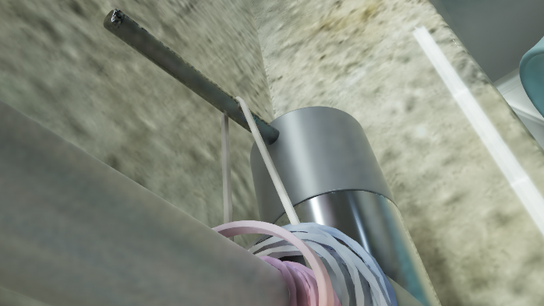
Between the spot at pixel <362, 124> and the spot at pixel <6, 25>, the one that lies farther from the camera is the spot at pixel <362, 124>.
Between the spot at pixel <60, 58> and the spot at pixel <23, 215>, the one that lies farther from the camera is the spot at pixel <60, 58>.
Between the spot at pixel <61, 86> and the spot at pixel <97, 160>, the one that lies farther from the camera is the spot at pixel <61, 86>.
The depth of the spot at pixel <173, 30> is 0.272 meters.
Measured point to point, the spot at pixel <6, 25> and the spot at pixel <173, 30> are 0.117 meters apart.
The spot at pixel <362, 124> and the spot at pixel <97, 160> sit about 0.219 meters from each other.
